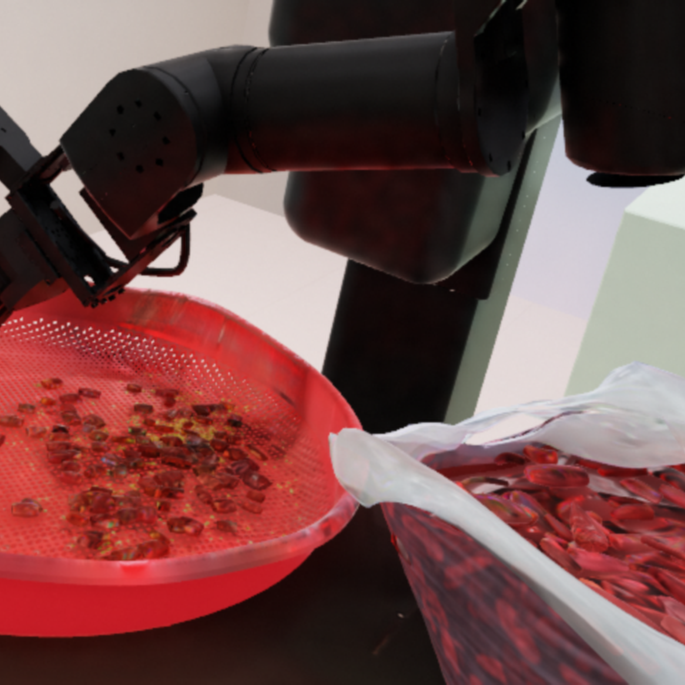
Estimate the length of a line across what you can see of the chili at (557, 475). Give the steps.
True size ≈ 4.3 cm
Endpoints: (525, 475), (587, 475)
Apparent size = 587 - 525 = 62 px
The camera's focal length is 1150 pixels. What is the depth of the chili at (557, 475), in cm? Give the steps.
Depth = focal length × true size / apparent size = 1150 × 4.3 / 62 = 79.8 cm
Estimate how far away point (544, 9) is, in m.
0.867
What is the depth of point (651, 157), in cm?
60.2
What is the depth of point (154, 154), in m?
0.669
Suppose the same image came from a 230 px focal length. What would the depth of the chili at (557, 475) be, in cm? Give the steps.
Depth = focal length × true size / apparent size = 230 × 4.3 / 62 = 16.0 cm
